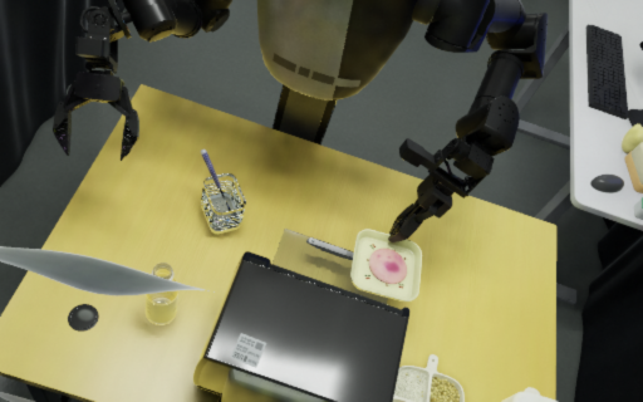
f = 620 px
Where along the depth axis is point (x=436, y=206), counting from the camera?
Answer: 1.31 metres
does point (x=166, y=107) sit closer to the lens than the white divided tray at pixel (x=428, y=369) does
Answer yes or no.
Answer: no
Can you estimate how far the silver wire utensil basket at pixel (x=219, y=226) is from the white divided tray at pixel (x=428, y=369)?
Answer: 0.57 metres
